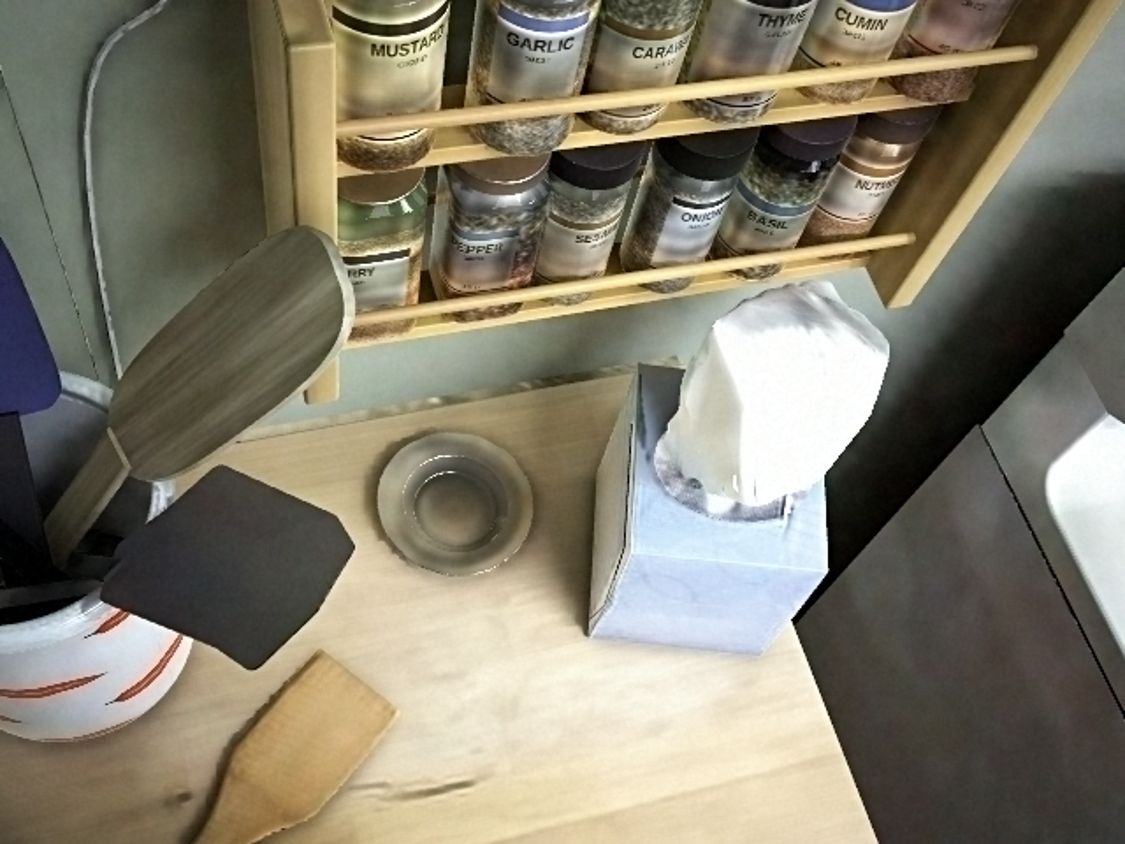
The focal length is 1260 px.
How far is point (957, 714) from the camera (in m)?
1.027
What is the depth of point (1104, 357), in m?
0.783
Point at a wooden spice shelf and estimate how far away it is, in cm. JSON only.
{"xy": [1045, 60], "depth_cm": 52.0}
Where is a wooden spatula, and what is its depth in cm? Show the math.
Location: (326, 705)
Edges: (244, 733), (325, 803)
Size in pixels = sqrt((325 - 244)^2 + (803 - 733)^2) = 107 px
Actual size: about 6.0 cm
Distance = focal length * actual size / size in pixels = 1260 * 6.0 / 107 = 70.7 cm
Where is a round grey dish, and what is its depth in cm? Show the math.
Location: (463, 510)
Edges: (378, 504), (532, 504)
Size in pixels = 532 - 378 = 154 px
Actual size: about 9.6 cm
Distance = focal length * actual size / size in pixels = 1260 * 9.6 / 154 = 78.5 cm
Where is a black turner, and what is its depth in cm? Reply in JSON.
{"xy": [176, 570], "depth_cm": 54.0}
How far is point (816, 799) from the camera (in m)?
0.738
